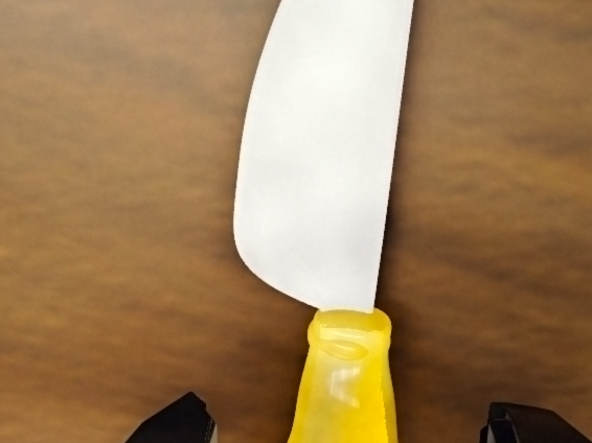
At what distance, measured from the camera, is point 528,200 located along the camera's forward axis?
5.65 inches

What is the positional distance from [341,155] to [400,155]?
1.2 cm

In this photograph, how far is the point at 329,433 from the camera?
0.140 m

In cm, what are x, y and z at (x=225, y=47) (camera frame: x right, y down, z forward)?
(-1.1, -2.8, 13.5)

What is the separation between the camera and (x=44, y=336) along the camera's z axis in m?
0.152

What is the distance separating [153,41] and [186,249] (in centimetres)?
3.6

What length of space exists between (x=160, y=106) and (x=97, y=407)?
0.197ft

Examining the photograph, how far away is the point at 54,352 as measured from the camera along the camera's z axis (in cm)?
15.3

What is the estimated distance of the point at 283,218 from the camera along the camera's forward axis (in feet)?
0.456

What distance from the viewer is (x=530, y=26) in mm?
134

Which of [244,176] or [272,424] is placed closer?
[244,176]

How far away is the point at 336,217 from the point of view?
13.8 centimetres

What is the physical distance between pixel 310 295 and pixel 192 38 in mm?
47

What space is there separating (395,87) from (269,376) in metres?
0.059

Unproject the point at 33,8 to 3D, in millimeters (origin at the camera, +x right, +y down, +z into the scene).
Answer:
(-42, -34, 133)

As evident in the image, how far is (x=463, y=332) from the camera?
152 millimetres

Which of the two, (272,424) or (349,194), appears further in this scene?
(272,424)

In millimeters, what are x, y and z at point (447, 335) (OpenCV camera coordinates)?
(28, 21, 152)

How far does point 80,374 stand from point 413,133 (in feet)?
0.249

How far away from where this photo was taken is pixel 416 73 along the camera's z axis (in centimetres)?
13.6
